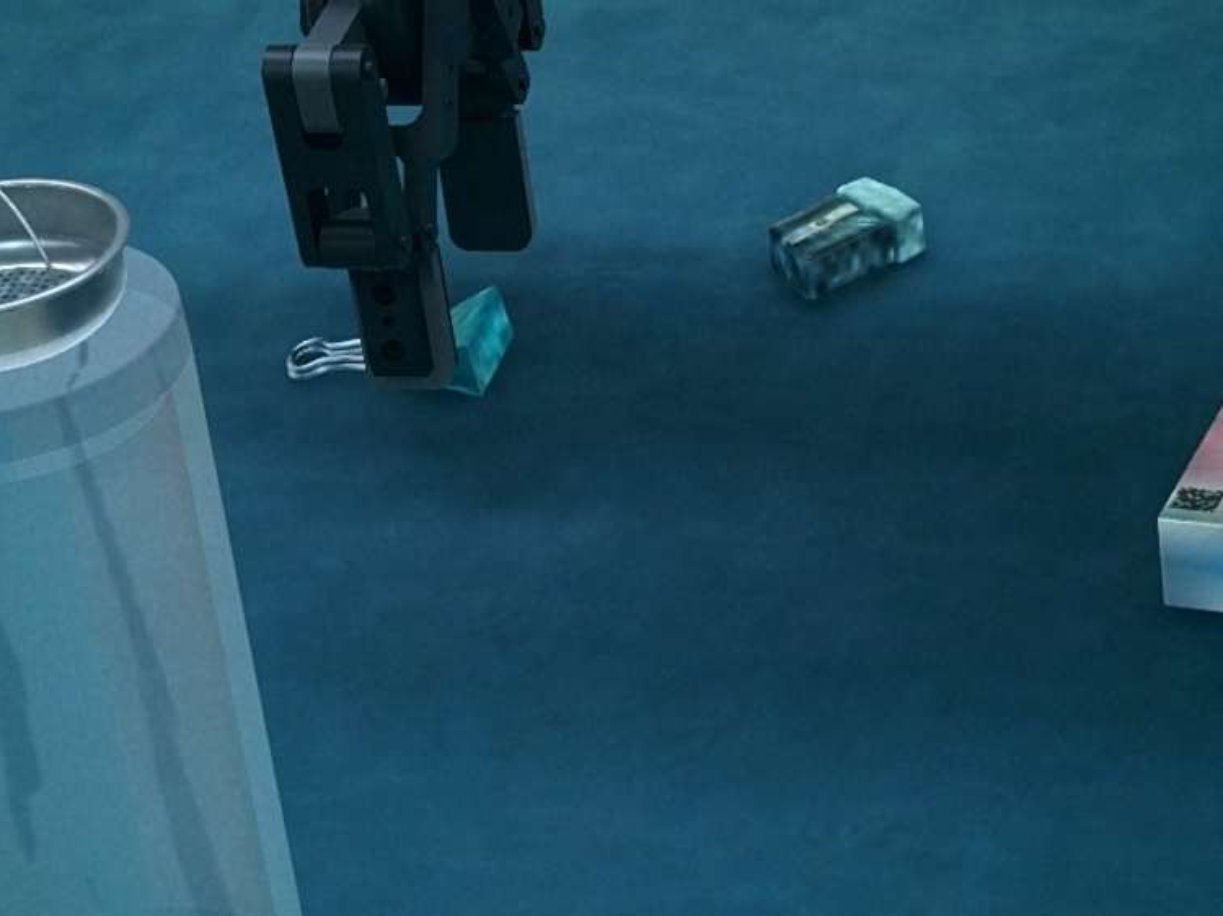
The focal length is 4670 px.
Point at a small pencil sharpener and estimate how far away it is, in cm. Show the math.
Location: (863, 245)
Edges: (772, 269), (918, 203)
Span in the image = sqrt((918 - 772)^2 + (269 - 203)^2) = 160 px
Physical span ≈ 4.1 cm
Depth = focal length * physical span / span in the image = 4670 * 4.1 / 160 = 119.7 cm
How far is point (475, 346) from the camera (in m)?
1.171
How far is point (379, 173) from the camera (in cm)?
108.6
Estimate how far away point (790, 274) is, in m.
1.195
